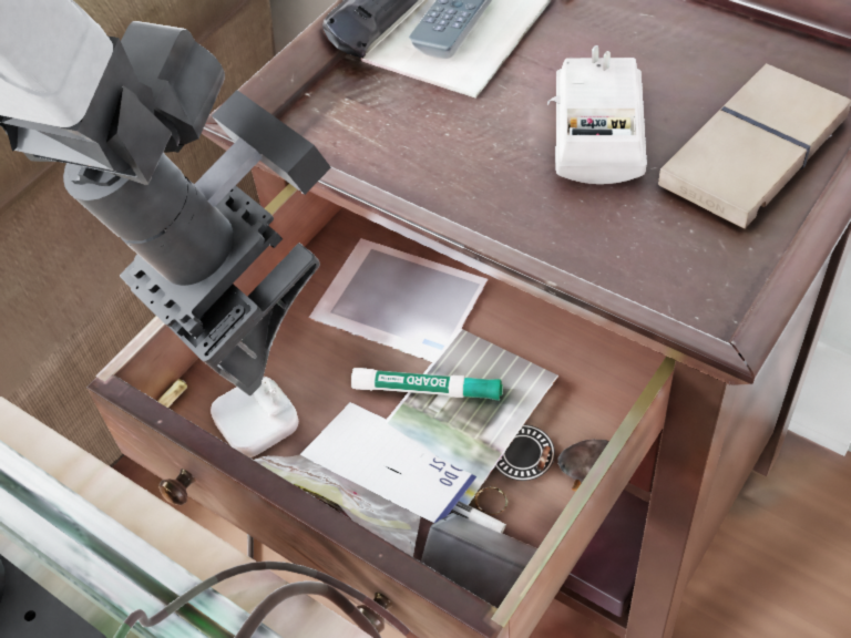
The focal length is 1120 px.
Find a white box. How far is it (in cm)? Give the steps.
Pixel: (601, 158)
Edges: (556, 117), (643, 112)
Apparent span = sqrt((643 - 556)^2 + (117 - 112)^2) = 87 px
Physical span: about 7.3 cm
Distance from the camera = focal length * physical span / apparent span = 1120 * 7.3 / 87 = 94.0 cm
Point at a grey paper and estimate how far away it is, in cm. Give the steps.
Pixel: (388, 283)
Edges: (335, 276), (464, 322)
Apparent span = sqrt((464 - 335)^2 + (322 - 276)^2) = 137 px
Physical span: about 12.8 cm
Distance from the camera = focal length * physical span / apparent span = 1120 * 12.8 / 137 = 104.6 cm
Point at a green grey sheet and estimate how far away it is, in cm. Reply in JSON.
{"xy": [458, 431], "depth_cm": 89.5}
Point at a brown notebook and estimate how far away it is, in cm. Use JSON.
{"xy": [745, 168], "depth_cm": 88.3}
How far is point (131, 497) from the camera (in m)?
0.70
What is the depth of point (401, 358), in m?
0.95
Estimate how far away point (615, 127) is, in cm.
91.0
